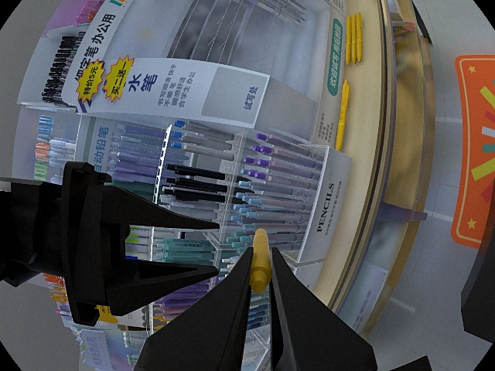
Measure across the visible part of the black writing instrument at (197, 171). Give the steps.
Real span: about 9.0 cm
Edge pixels: (166, 166), (225, 177)
Apparent span = sqrt((225 - 166)^2 + (177 - 166)^2) = 60 px
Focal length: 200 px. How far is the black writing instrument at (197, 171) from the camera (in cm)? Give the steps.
Depth = focal length * real span / apparent span = 200 * 9.0 / 60 = 30.0 cm
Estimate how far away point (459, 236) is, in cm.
49.2
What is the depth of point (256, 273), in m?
0.079
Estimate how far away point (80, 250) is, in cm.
8.0
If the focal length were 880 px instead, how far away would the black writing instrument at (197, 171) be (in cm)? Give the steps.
Depth = focal length * real span / apparent span = 880 * 9.0 / 60 = 132.0 cm
